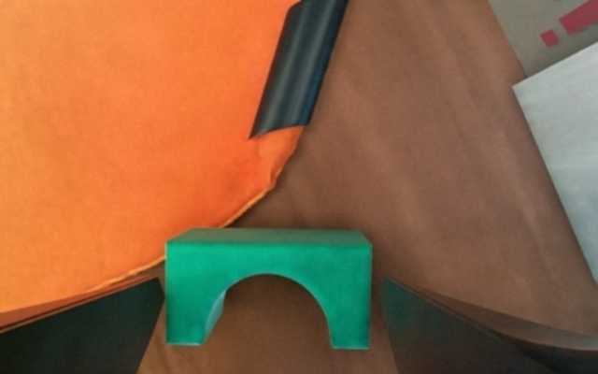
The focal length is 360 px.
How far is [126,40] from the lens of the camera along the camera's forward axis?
0.140 metres

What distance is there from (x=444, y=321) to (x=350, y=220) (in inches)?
2.56

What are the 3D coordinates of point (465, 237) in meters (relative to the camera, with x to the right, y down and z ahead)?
(0.060, 0.018, 0.131)

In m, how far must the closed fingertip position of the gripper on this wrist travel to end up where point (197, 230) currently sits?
0.032

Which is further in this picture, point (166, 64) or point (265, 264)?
point (166, 64)

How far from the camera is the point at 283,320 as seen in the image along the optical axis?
139 millimetres

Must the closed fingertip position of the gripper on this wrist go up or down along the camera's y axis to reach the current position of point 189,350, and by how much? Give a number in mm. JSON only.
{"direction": "down", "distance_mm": 32}

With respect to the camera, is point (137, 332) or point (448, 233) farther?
point (448, 233)

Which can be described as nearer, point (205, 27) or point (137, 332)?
point (137, 332)

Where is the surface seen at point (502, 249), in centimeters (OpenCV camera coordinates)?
(7.2, 2.2, 12.9)

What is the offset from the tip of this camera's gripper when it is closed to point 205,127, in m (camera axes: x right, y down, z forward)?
(-0.026, -0.055, 0.016)

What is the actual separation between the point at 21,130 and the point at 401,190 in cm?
15.1

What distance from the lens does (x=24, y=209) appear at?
0.147 meters

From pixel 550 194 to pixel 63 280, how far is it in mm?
187

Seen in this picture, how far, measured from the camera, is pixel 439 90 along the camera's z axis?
13.0cm

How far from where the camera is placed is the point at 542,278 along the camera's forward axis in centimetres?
12.8

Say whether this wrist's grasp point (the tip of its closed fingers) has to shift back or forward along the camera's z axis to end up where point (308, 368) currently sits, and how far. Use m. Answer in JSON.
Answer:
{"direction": "forward", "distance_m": 0.018}

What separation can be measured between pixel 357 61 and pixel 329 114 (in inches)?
0.85

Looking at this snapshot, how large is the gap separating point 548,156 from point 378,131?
57 mm

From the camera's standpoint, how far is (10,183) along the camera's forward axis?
0.148 m

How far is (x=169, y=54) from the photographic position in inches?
5.43

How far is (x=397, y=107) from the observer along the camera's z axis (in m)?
0.132

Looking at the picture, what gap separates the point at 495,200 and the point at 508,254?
20 millimetres

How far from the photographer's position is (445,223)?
13.1 centimetres

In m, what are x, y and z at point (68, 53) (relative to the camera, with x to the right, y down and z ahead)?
(-0.090, -0.052, 0.142)
